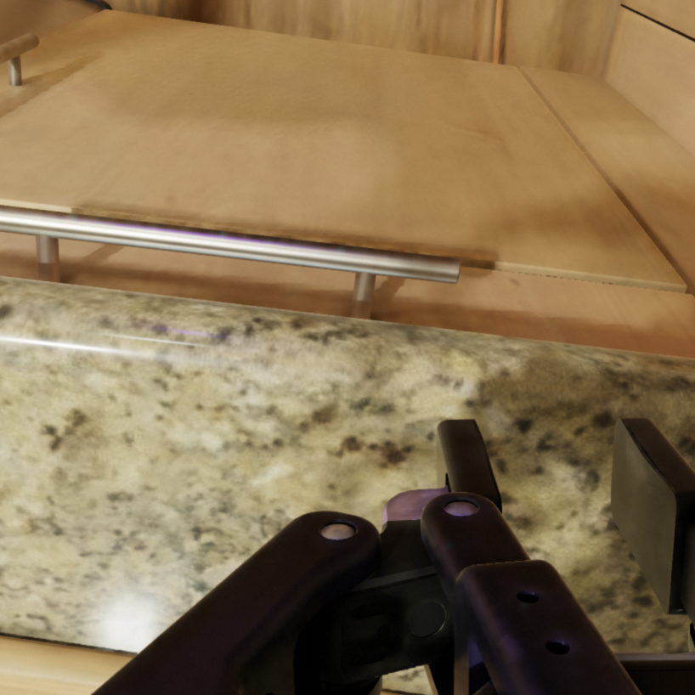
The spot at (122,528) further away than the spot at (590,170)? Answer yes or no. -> No.
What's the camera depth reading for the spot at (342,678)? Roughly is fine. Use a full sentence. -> In this image, the depth of the spot at (342,678) is roughly 5 in.
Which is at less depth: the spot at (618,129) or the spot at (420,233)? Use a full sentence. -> Of the spot at (420,233) and the spot at (618,129), the one nearer the lens is the spot at (420,233).
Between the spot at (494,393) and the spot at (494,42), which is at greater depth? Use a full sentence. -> Between the spot at (494,42) and the spot at (494,393), the one that lies farther from the camera is the spot at (494,42).
